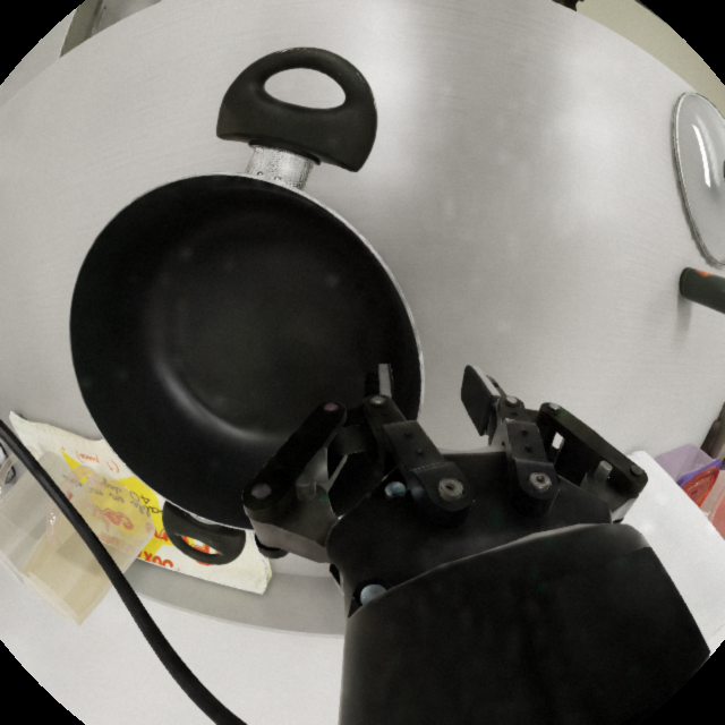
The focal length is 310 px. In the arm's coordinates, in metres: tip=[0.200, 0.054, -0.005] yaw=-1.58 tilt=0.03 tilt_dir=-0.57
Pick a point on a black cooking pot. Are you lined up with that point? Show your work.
Black cooking pot: pixel (196, 341)
Where the gripper would land: (404, 329)
Error right in the image ≈ -0.186 m
Error up in the image ≈ -0.011 m
Image right, in the arm's axes = (cos(yaw), sin(yaw)) = (cos(-1.58), sin(-1.58)) = (-0.009, -1.000)
Image up, in the arm's axes = (-sin(yaw), cos(yaw)) = (1.000, -0.009)
Move = error right × image right + error up × image up = -0.186 × (-0.009, -1.000) + (-0.011) × (1.000, -0.009) = (-0.009, 0.186) m
Goal = tip + move = (0.200, 0.054) + (-0.009, 0.186) = (0.191, 0.240) m
Distance to move = √((-0.009)² + 0.186²) = 0.186 m
Lined up (within 0.02 m)? 0.186 ≥ 0.02, so no
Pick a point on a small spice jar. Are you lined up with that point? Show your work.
Small spice jar: pixel (699, 288)
Where the gripper would land: (404, 329)
Error right in the image ≈ 0.336 m
Error up in the image ≈ 0.081 m
Image right, in the arm's axes = (cos(yaw), sin(yaw)) = (cos(-1.58), sin(-1.58)) = (-0.009, -1.000)
Image up, in the arm's axes = (-sin(yaw), cos(yaw)) = (1.000, -0.009)
Move = error right × image right + error up × image up = 0.336 × (-0.009, -1.000) + 0.081 × (1.000, -0.009) = (0.078, -0.337) m
Goal = tip + move = (0.200, 0.054) + (0.078, -0.337) = (0.278, -0.283) m
Distance to move = √(0.078² + (-0.337)²) = 0.346 m
Lined up (within 0.02 m)? 0.346 ≥ 0.02, so no
